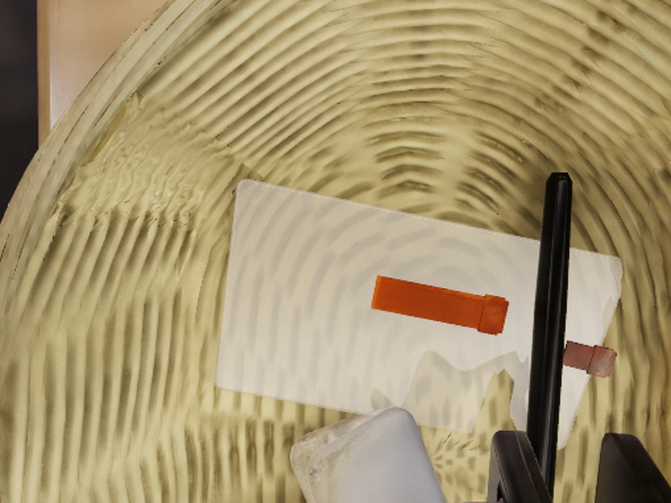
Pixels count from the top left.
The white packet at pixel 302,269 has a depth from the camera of 190 millimeters.
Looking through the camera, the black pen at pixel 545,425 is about 184 millimeters away.
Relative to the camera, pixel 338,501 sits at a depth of 182 millimeters.
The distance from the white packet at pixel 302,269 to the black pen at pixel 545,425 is 65 millimeters.
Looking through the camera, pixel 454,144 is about 190 millimeters away.
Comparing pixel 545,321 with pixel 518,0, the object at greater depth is pixel 545,321.
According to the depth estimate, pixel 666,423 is 185 millimeters from the camera.
